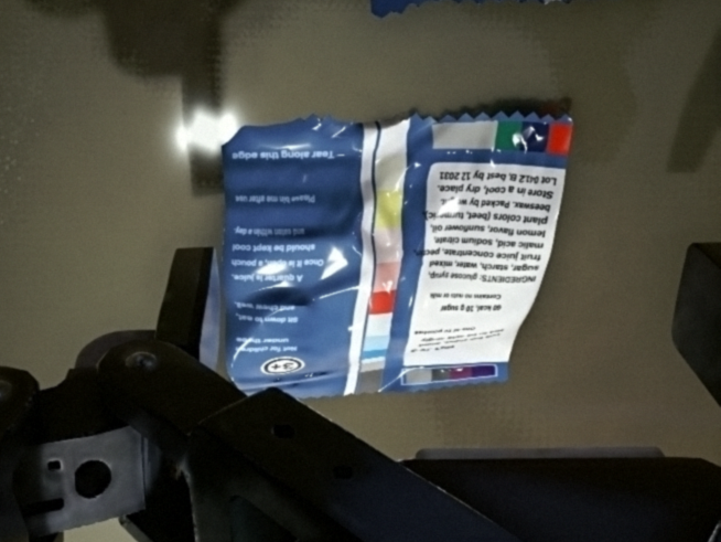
Should the end effector go left or right so it's aligned with the point at 470,393?
Answer:
Right
Estimate how much forward motion is left before the fingertips come level with the point at 470,393.
Answer:
About 1.0 in
Give me the in-plane correction for aiming the gripper at the point at 613,176.
Answer:
Right 1.4 in and up 0.6 in
how far till the fingertips are even with the point at 530,332
Answer:
About 0.8 in
